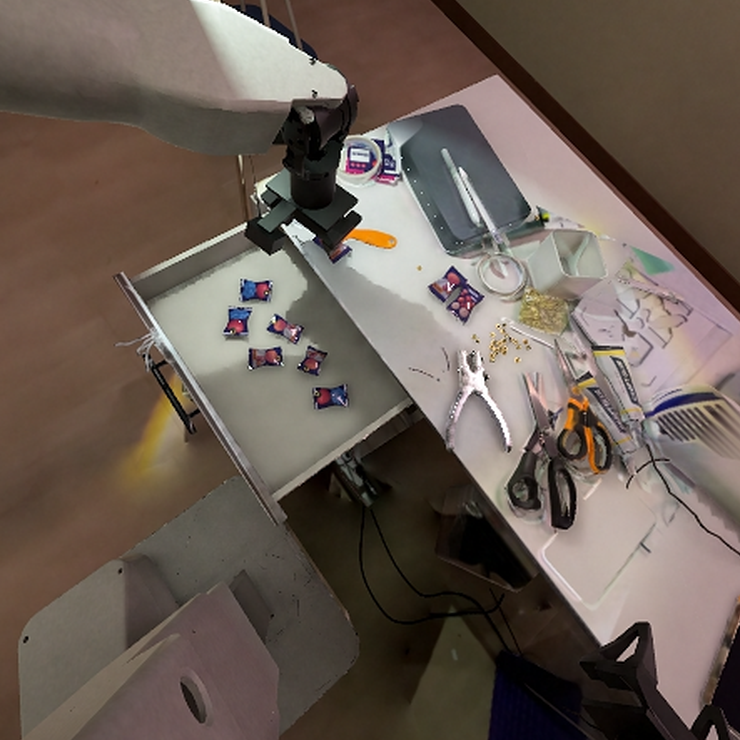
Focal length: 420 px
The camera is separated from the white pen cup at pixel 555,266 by 2.2 feet.
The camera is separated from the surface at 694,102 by 4.9 feet.
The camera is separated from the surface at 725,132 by 4.8 feet.
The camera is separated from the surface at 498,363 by 2.2 feet.
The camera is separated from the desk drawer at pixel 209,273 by 2.4 feet.
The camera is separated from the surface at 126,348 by 4.3 feet.
